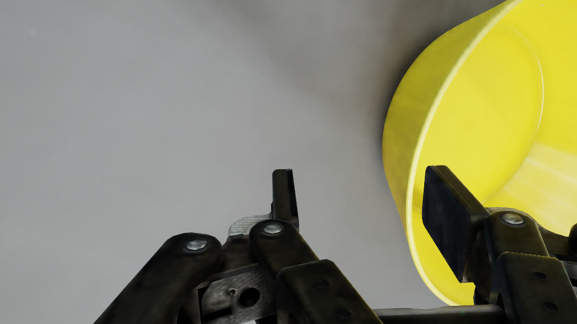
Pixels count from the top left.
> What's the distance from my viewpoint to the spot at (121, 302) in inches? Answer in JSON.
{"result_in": 3.8}
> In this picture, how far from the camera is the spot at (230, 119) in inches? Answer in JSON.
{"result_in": 9.4}
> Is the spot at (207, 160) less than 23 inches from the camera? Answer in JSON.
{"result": true}
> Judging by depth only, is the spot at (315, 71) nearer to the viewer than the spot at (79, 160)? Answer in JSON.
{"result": false}
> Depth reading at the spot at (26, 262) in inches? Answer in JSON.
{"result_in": 8.7}
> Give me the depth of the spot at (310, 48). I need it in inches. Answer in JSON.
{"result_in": 9.6}
